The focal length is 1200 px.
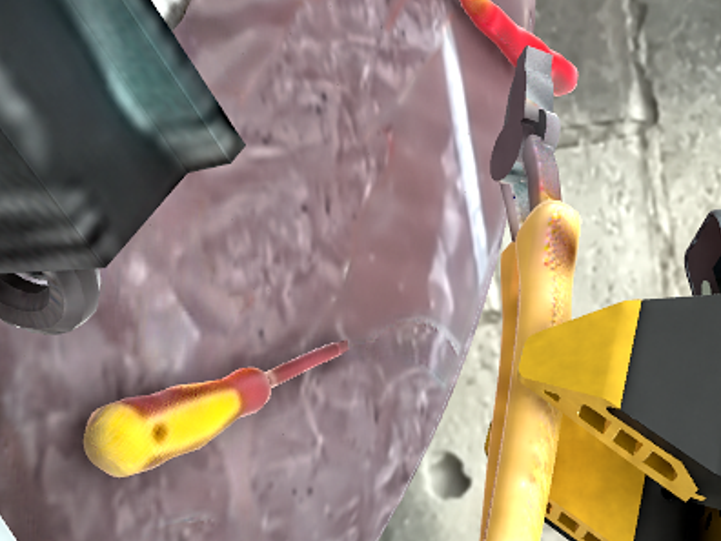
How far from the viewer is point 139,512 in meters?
0.465

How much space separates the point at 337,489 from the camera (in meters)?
0.564

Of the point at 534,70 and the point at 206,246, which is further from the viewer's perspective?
the point at 206,246

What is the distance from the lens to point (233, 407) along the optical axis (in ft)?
1.564

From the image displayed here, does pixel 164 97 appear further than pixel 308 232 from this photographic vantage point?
No

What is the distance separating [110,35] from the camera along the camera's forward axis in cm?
14.6

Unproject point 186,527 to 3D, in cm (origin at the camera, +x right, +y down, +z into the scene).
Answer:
(-7.0, 10.3, 48.4)

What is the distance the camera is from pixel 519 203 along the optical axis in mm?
446

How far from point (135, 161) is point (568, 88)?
2.005 feet

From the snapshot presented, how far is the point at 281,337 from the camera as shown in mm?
537

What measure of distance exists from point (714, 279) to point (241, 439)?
0.206 meters

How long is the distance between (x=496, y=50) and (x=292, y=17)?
18.7cm

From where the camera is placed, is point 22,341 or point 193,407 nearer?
point 22,341

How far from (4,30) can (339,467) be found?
44.6 centimetres

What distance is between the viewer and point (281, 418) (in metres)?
0.534

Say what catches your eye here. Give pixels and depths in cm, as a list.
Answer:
- red screwdriver [481,15]: 66.8 cm
- yellow handled pliers [530,436]: 36.6 cm

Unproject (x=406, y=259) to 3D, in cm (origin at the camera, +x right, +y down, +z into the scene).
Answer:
(2.4, -0.6, 61.9)

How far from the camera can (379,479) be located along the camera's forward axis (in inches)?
23.26
